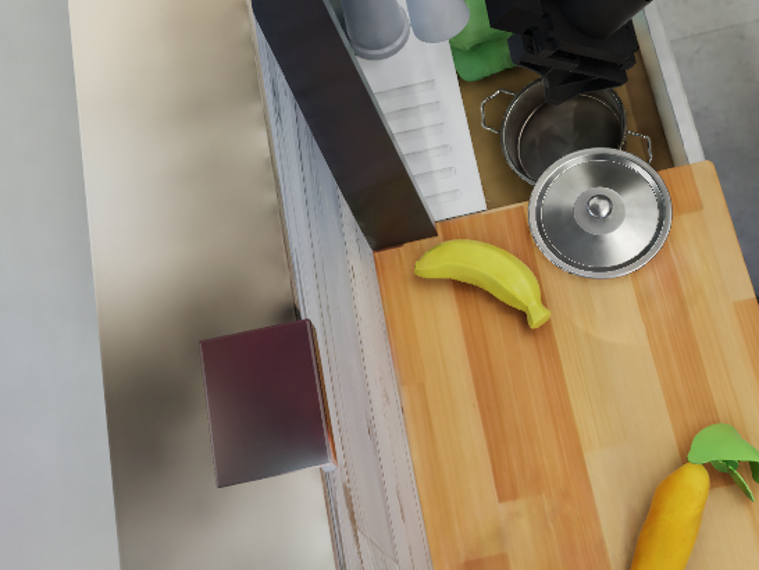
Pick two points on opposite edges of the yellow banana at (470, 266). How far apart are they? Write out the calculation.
True span ≈ 8.2 cm
Opposite edges: (430, 248), (540, 299)
Span in pixels = √((540 - 430)² + (299 - 248)²) = 121 px
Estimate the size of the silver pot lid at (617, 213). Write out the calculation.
True span ≈ 9.9 cm
Opposite edges: (528, 213), (672, 213)
Span in pixels = 672 - 528 = 144 px
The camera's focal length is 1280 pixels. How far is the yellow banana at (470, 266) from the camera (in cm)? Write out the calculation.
Distance from the camera = focal length · true span / span in pixels = 1280 · 8.2 / 121 = 86.7 cm
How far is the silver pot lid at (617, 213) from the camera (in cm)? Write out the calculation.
Distance from the camera = focal length · true span / span in pixels = 1280 · 9.9 / 144 = 88.0 cm
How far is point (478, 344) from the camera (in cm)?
86.2
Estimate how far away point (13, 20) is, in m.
1.705
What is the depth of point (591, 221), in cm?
88.2
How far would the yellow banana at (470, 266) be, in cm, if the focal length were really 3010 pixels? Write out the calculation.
Distance from the camera = focal length · true span / span in pixels = 3010 · 8.2 / 121 = 204.0 cm
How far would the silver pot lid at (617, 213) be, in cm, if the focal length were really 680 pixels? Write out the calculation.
Distance from the camera = focal length · true span / span in pixels = 680 · 9.9 / 144 = 46.8 cm
